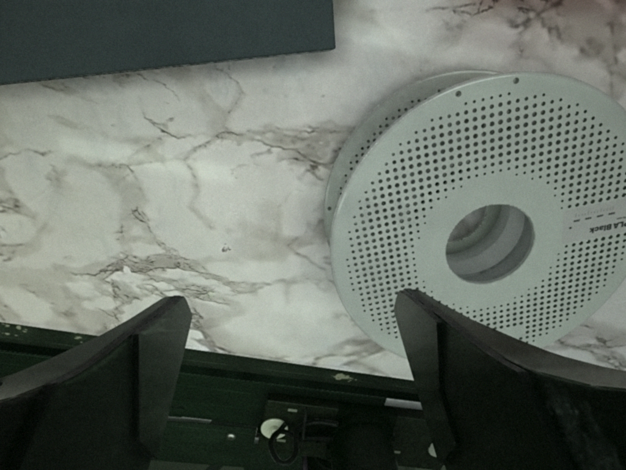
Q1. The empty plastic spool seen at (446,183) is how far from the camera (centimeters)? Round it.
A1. 22 centimeters

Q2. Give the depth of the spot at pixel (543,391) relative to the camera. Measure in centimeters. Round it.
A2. 7 centimeters

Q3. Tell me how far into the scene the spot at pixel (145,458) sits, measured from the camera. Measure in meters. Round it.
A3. 0.11 meters

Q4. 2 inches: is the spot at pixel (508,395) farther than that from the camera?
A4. Yes

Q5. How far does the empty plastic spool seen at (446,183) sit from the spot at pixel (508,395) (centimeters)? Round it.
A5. 16 centimeters

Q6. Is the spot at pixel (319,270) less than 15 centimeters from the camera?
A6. No

